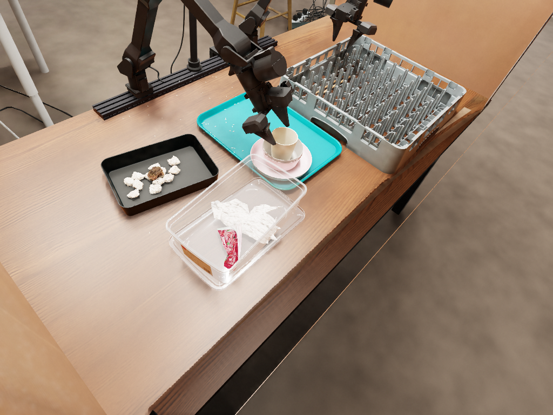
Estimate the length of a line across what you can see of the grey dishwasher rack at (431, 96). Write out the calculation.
True span ≈ 50.4 cm
Edges: (312, 55), (430, 134)
Span in pixels = √((430 − 312)² + (134 − 55)²) = 142 px
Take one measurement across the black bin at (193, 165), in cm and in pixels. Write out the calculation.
True span ≈ 27.2 cm
Edges: (111, 189), (207, 153)
Span in pixels = √((207 − 111)² + (189 − 153)²) = 103 px
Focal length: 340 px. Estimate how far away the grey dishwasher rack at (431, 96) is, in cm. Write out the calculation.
Depth = focal length × true span ÷ span in pixels = 340 × 50.4 ÷ 142 = 120.7 cm
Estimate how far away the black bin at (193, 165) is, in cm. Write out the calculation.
Depth = focal length × true span ÷ span in pixels = 340 × 27.2 ÷ 103 = 89.8 cm
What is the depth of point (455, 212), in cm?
202.2
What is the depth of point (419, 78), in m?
1.270
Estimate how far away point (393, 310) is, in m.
1.599
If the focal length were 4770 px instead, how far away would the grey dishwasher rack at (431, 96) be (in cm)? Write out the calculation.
Depth = focal length × true span ÷ span in pixels = 4770 × 50.4 ÷ 142 = 1693.0 cm
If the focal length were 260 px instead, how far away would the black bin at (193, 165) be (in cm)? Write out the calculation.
Depth = focal length × true span ÷ span in pixels = 260 × 27.2 ÷ 103 = 68.7 cm
